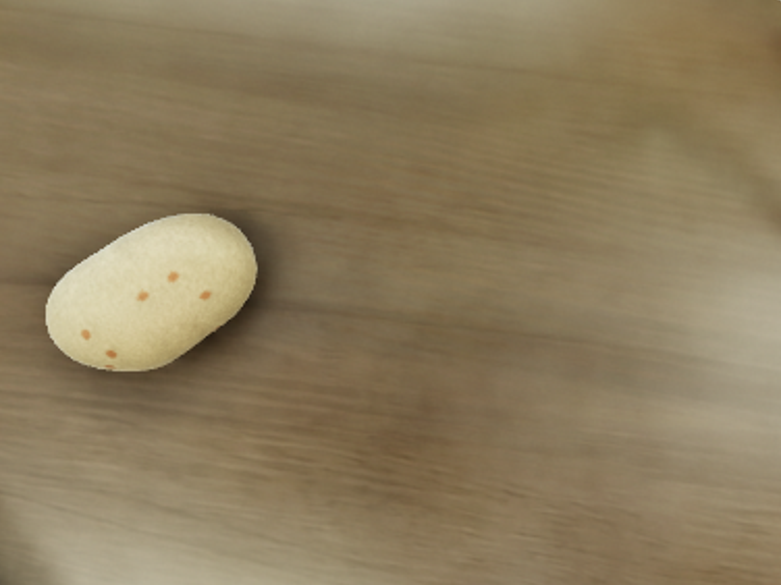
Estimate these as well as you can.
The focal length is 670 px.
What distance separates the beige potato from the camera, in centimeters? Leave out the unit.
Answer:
18.8
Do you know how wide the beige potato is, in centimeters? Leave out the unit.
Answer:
3.8
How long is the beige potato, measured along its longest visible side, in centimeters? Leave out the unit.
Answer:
6.1
